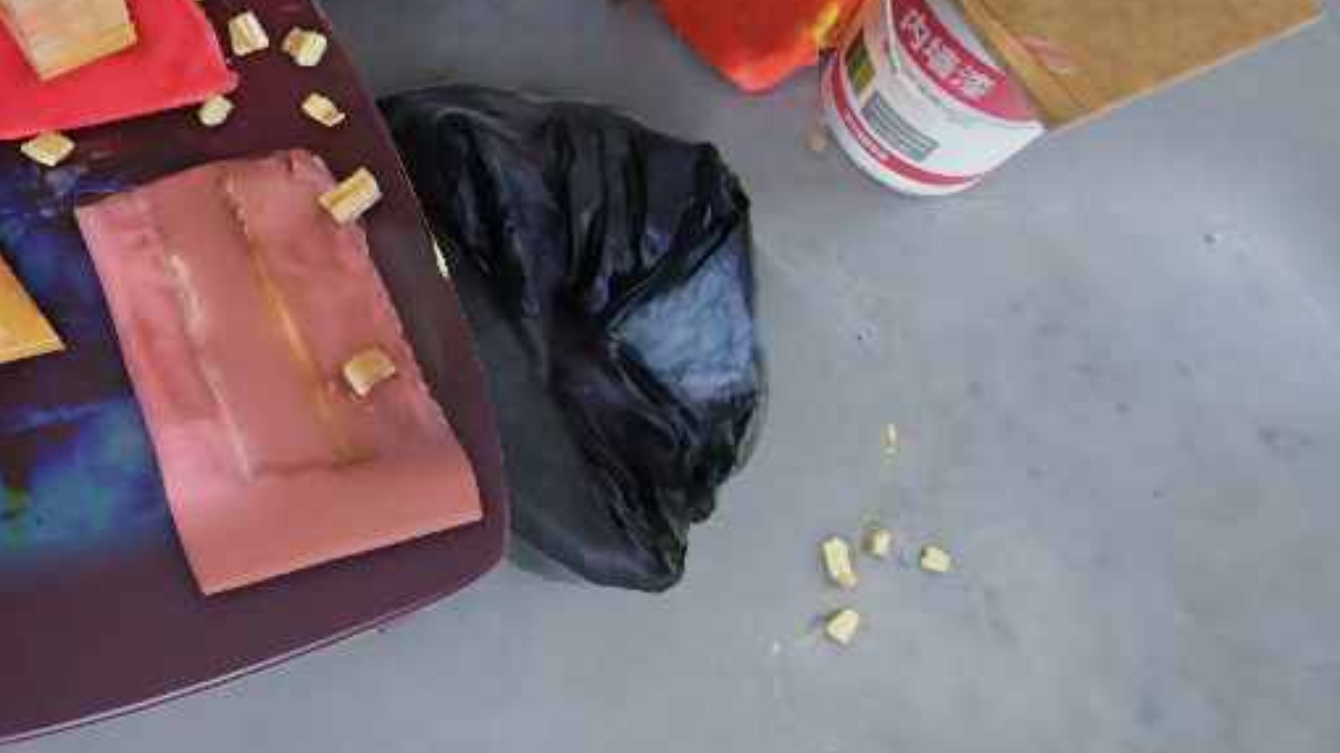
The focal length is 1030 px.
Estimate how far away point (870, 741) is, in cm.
104.8
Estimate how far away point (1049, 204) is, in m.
1.38
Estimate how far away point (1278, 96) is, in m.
1.60
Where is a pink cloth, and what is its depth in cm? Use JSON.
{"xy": [269, 480], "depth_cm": 56.4}
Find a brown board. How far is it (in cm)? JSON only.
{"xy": [1114, 25], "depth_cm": 98.4}
